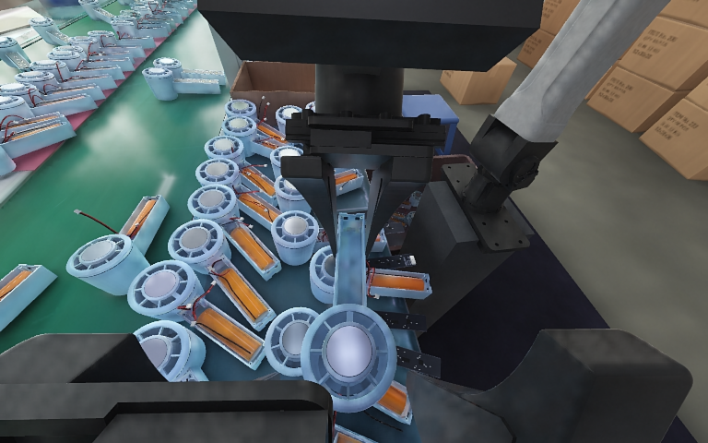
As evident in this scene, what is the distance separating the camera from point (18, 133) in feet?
1.40

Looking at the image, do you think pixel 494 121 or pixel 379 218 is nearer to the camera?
pixel 379 218

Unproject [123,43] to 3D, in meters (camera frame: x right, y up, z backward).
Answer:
(-0.709, 0.547, -0.733)

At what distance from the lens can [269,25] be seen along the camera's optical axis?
0.217 ft

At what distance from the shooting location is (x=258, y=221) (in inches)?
14.39

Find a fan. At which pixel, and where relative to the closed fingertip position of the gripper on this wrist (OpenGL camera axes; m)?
(85, 104), offset (-0.595, 0.353, -0.392)

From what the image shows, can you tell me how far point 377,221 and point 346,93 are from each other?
85 millimetres

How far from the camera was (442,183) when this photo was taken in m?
0.46

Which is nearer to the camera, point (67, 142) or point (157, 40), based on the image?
point (67, 142)

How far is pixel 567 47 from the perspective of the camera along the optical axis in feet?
0.76

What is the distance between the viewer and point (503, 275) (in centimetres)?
121.2

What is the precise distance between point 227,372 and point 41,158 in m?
0.55

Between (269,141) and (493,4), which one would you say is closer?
(493,4)

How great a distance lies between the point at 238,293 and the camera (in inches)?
10.93

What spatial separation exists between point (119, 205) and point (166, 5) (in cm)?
117.5

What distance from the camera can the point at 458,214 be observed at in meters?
0.41

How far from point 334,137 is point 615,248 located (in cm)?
196.0

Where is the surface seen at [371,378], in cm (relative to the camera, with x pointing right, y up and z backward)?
(1.0, -9.1, -13.7)
